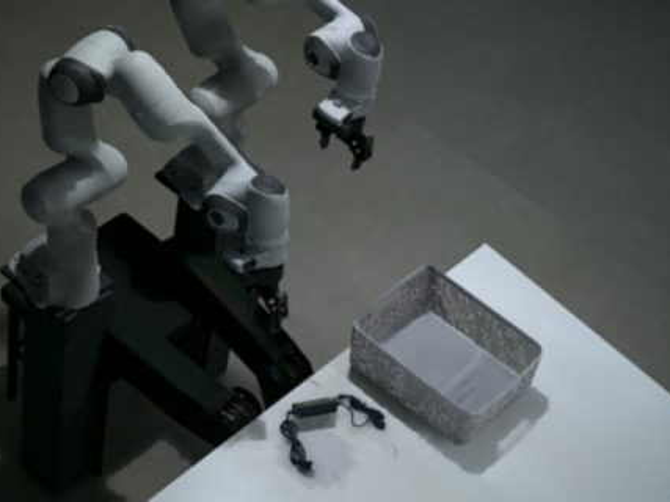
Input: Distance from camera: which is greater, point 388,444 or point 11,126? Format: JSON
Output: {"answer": "point 11,126"}
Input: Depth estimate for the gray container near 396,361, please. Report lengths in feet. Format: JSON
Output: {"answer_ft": 11.1}
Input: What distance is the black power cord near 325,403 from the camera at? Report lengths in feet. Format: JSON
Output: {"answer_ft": 11.0}
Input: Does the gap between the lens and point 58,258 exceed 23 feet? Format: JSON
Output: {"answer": false}
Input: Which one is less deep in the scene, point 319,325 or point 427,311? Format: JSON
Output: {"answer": "point 427,311"}
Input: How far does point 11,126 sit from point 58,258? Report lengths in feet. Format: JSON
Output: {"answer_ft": 5.3}
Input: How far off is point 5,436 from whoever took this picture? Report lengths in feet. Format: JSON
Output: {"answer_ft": 13.6}
